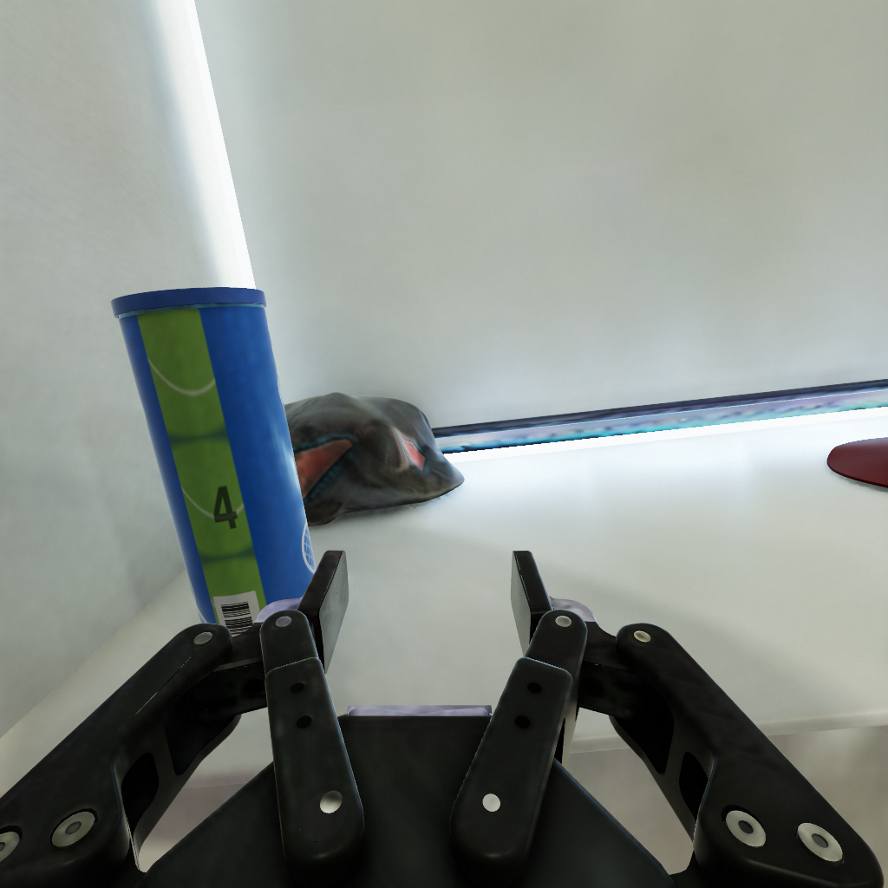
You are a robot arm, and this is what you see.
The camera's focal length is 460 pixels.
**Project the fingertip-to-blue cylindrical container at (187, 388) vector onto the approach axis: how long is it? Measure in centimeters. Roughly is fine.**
7 cm

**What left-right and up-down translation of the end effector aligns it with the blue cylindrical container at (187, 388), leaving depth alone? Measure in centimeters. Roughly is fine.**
left 12 cm, up 6 cm

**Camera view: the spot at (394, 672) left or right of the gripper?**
left

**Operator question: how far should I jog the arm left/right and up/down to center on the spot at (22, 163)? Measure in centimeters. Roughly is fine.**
left 26 cm, up 18 cm

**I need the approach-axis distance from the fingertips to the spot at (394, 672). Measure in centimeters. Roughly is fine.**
5 cm

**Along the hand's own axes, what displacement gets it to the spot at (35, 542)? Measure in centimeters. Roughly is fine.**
left 23 cm, down 3 cm, forward 8 cm

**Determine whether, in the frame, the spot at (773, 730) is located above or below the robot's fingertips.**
below

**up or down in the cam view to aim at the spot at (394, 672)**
down

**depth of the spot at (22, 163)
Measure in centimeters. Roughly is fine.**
28 cm

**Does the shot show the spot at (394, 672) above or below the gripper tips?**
below

